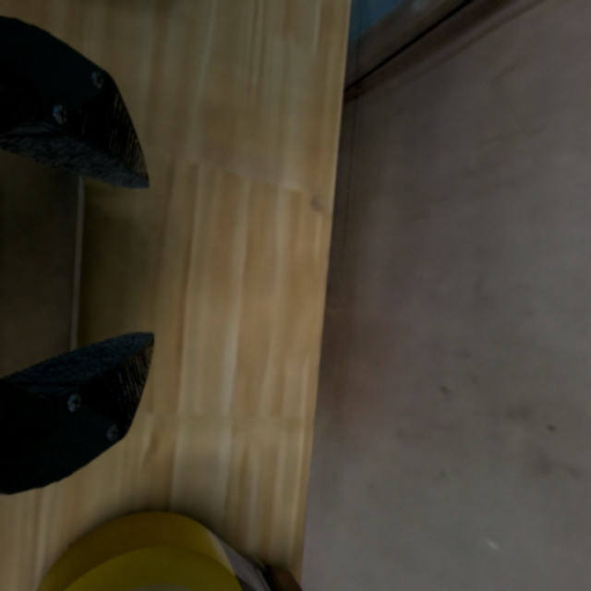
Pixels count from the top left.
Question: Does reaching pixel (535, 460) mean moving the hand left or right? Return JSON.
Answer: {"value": "right"}

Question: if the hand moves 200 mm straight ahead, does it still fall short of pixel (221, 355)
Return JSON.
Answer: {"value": false}

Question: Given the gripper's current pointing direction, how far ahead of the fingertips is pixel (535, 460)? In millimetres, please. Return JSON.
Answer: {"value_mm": 169}

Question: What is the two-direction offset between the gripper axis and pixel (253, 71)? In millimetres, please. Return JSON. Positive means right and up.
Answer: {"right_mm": 17, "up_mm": 139}

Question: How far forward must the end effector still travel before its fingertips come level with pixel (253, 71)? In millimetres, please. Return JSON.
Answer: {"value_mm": 147}

